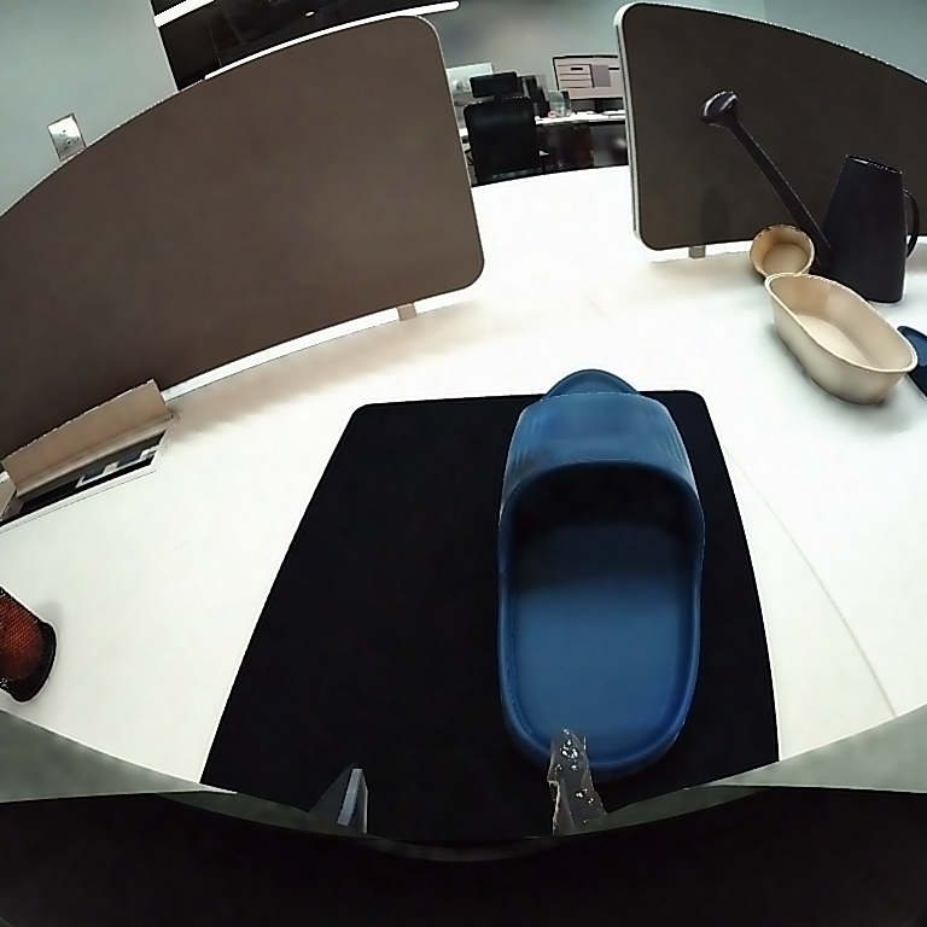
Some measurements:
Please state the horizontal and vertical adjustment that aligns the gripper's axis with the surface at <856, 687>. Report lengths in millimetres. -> Right 207 millimetres and down 47 millimetres.
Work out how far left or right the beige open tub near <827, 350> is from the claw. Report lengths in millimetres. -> Right 285 millimetres.
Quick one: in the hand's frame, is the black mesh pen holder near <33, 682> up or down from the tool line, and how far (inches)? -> Down 5.2 inches.
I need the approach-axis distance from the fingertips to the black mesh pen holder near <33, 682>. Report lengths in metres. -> 0.105 metres.
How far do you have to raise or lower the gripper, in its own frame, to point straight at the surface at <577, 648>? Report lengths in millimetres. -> Down 27 millimetres.
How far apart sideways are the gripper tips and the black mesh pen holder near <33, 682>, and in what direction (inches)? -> Left 14.2 inches.
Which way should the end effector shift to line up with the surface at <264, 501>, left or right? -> Left.
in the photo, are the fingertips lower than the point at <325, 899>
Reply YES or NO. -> NO.
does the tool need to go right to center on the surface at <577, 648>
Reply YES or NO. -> YES.
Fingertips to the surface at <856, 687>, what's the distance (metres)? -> 0.218 metres.
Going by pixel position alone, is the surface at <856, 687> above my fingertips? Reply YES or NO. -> YES.
